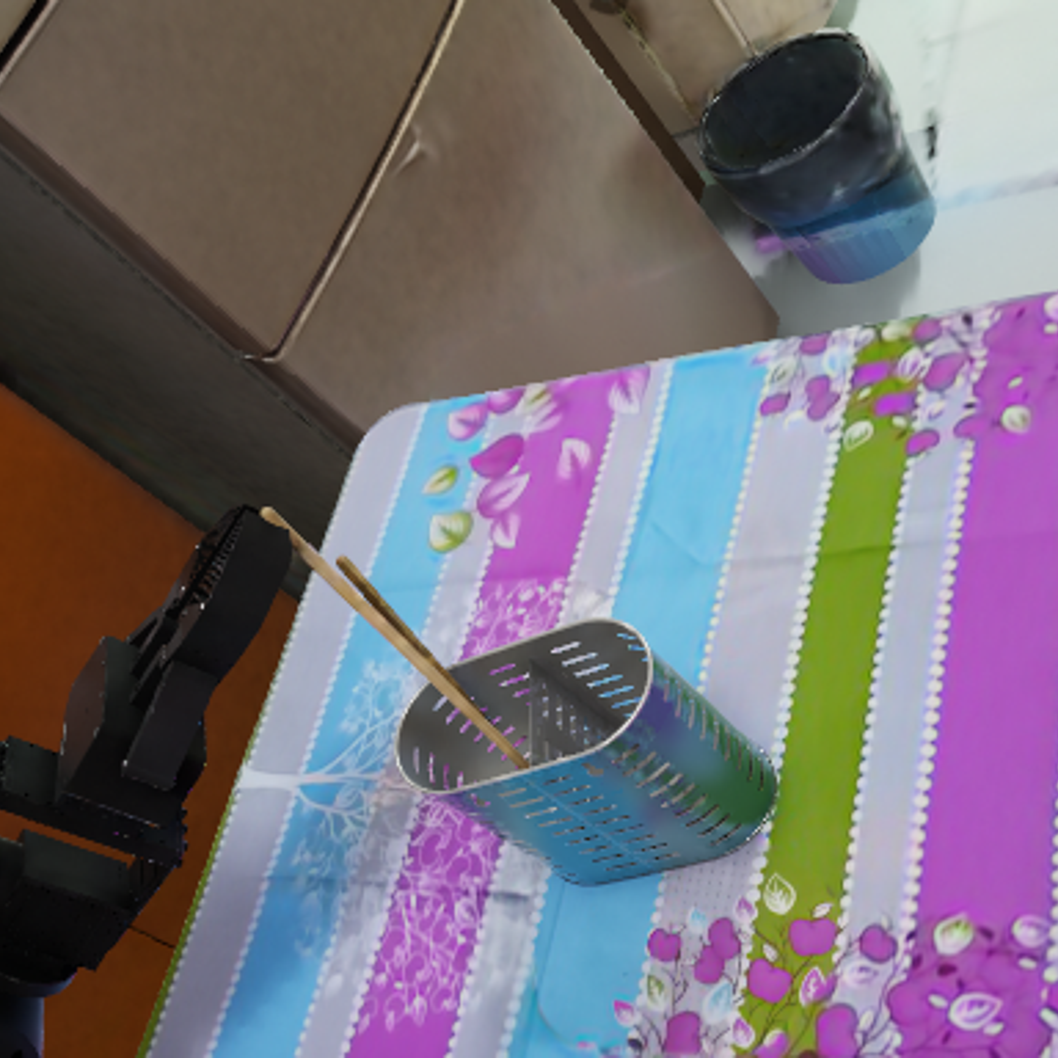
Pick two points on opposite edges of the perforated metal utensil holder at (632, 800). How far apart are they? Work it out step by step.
Physical span ≈ 16.2 cm
Opposite edges: (471, 658), (691, 867)
Span in pixels = √((691 − 471)² + (867 − 658)²) = 303 px
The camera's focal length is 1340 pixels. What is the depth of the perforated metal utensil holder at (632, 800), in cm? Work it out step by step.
Depth = focal length × physical span / span in pixels = 1340 × 16.2 / 303 = 71.6 cm
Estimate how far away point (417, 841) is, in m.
0.85
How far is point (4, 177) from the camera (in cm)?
113.6
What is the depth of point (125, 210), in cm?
111.3
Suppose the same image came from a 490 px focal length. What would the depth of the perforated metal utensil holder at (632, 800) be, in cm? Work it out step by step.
Depth = focal length × physical span / span in pixels = 490 × 16.2 / 303 = 26.2 cm
